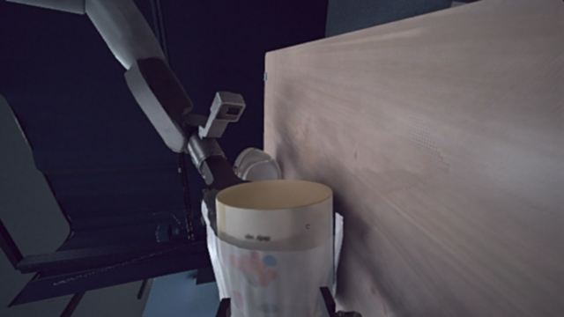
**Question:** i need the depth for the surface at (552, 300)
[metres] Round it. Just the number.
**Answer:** 0.08

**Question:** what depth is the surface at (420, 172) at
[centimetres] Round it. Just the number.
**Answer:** 13

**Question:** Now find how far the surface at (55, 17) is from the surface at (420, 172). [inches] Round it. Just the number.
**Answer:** 75

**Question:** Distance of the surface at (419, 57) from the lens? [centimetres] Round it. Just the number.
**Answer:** 13

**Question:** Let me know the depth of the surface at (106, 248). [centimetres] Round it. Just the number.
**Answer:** 153

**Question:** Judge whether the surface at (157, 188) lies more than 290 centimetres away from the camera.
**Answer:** No

